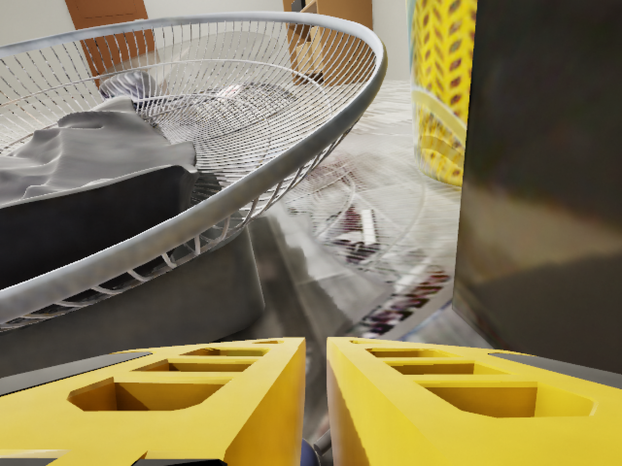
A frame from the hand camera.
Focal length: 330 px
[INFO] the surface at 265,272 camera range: 9.6 inches
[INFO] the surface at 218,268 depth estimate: 6.7 inches
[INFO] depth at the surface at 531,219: 4.8 inches
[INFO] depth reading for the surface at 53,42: 15.1 inches
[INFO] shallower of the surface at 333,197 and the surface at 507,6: the surface at 507,6
